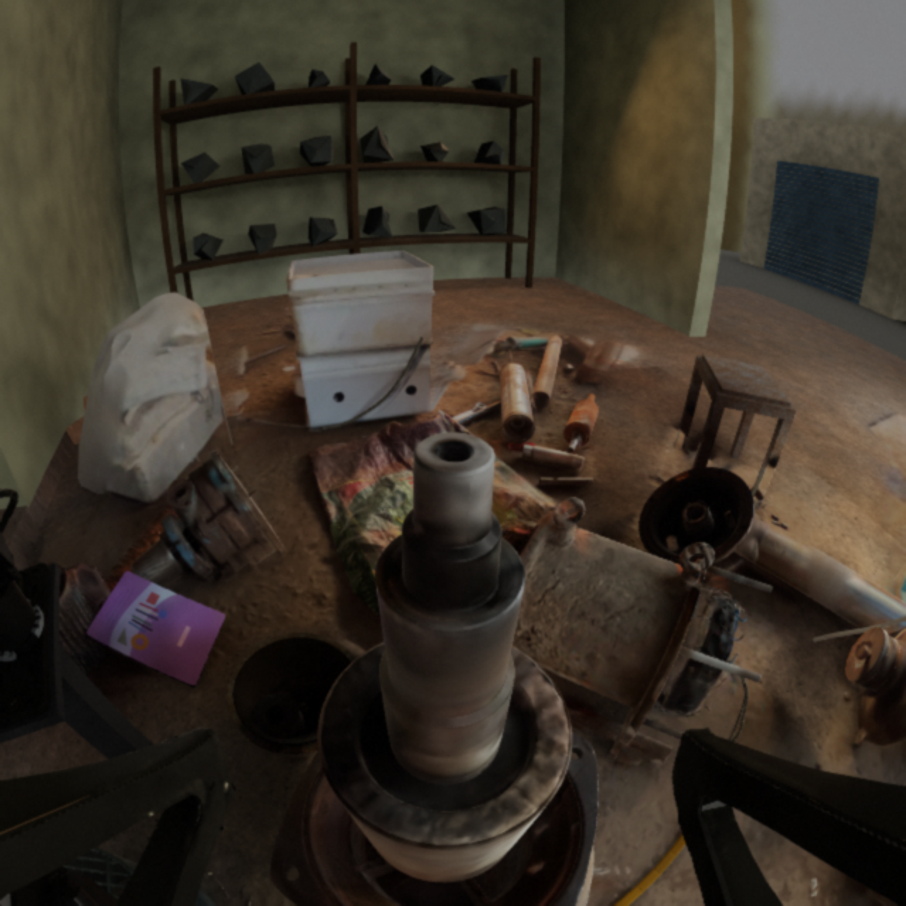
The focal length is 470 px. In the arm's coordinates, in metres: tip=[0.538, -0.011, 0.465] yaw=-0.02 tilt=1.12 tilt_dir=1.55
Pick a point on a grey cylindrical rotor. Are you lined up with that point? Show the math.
Grey cylindrical rotor: at (405, 719)
Spot straight below the gripper: (448, 898)
Offset right in the picture ≈ -0.014 m
Offset up in the picture ≈ 0.035 m
Picture right, in the arm's axes = (cos(yaw), sin(yaw)) = (cos(-0.02), sin(-0.02)) = (1.000, -0.020)
Picture up, in the arm's axes = (-sin(yaw), cos(yaw)) = (0.020, 1.000)
Move = offset right * picture right + offset up * picture up = -0.014 * (1.000, -0.020) + 0.035 * (0.020, 1.000) = (-0.013, 0.035) m
Target = tip + move = (0.538, -0.011) + (-0.013, 0.035) = (0.525, 0.024) m
Length of the move = sqrt((-0.013)^2 + 0.035^2) = 0.037 m
Lined up (within 0.02 m)? 0.037 >= 0.02, so no
